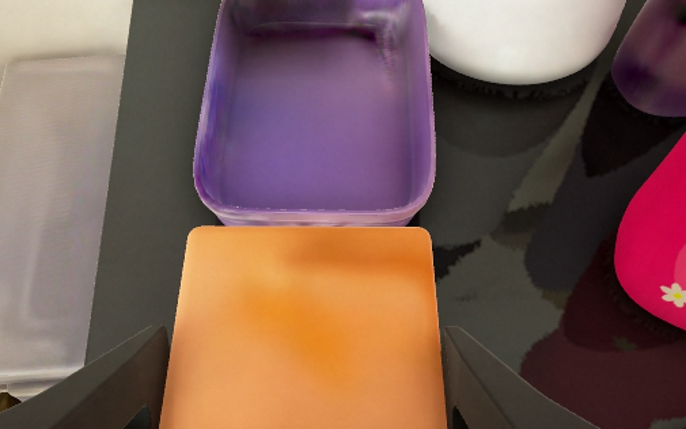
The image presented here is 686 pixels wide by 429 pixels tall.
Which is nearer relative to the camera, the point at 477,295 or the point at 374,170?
the point at 477,295

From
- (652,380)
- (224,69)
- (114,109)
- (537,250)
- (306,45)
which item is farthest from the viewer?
(114,109)

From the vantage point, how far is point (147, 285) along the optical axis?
20.3 cm

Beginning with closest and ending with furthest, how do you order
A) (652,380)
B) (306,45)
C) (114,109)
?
1. (652,380)
2. (306,45)
3. (114,109)

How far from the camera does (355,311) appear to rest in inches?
4.82

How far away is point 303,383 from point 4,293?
0.591 feet

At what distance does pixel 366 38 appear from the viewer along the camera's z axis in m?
0.26

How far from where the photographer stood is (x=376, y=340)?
11.9 centimetres

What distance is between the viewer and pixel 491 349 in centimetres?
19.4

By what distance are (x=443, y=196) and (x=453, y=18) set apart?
0.07 m

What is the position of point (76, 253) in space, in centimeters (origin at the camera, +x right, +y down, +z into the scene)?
(-10.6, 1.5, 25.5)

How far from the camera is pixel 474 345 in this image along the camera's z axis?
0.343 ft

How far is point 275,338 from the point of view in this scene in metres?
0.12

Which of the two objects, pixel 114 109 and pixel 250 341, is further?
pixel 114 109

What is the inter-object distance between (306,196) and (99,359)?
0.12 meters

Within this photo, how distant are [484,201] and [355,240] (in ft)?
0.34

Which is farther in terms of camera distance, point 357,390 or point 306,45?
point 306,45

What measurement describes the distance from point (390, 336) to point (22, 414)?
0.209ft

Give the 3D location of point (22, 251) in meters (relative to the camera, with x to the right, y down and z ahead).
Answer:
(-0.127, 0.015, 0.256)

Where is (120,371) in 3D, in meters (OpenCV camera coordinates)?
(-0.032, 0.023, 0.094)

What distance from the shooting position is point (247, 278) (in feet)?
0.41

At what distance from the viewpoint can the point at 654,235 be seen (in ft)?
0.59

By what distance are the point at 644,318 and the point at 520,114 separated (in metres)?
0.09
